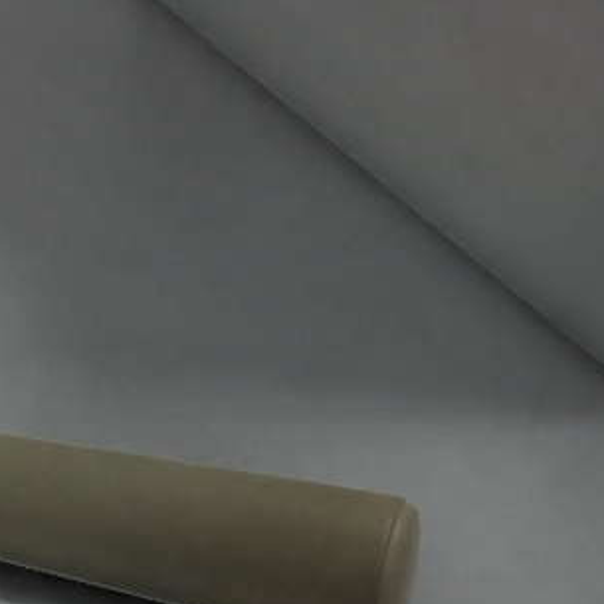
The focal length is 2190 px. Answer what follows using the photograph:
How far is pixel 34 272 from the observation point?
41.3cm

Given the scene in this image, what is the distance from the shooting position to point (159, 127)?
49.1 centimetres

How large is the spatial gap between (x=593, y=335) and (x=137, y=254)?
0.293 ft

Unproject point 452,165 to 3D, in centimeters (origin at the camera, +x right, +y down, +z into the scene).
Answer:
(3.0, -2.8, 44.4)

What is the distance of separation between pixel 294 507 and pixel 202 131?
0.20 metres

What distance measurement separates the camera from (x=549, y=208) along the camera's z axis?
413 mm

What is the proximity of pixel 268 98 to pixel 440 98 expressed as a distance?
8.0 centimetres

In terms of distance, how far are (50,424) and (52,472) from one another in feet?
0.17

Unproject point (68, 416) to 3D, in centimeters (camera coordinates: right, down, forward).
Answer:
(-3.9, 1.9, 36.2)

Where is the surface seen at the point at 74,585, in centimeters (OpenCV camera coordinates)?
(-3.3, 4.1, 31.6)

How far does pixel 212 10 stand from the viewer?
543mm

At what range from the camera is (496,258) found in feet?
1.42

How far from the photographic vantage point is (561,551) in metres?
0.34

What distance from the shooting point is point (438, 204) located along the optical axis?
0.45 m

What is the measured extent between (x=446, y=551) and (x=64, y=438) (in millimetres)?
65

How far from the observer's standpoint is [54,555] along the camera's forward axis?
308mm

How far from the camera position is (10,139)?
18.65 inches
